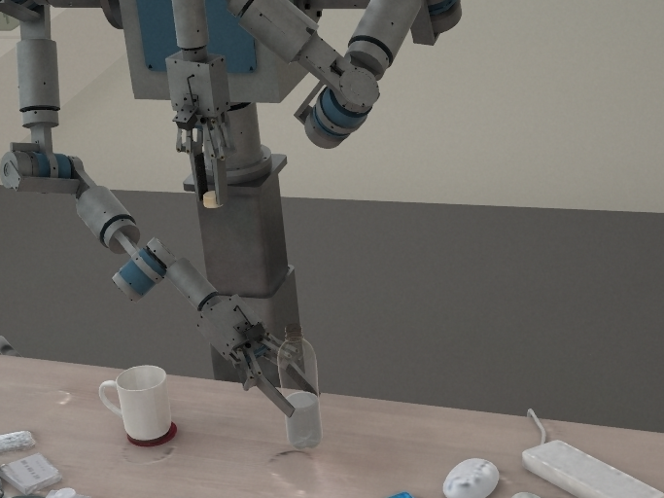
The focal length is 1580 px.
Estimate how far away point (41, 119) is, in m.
2.812
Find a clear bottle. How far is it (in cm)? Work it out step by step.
Pixel: (292, 366)
Endpoints: (293, 322), (304, 448)
Apparent span = sqrt((304 - 293)^2 + (448 - 322)^2) = 126 px
Physical span: about 21.3 cm
Distance = focal length * physical span / apparent span = 1580 * 21.3 / 126 = 267.1 cm
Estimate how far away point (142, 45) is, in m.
2.672
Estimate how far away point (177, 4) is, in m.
2.251
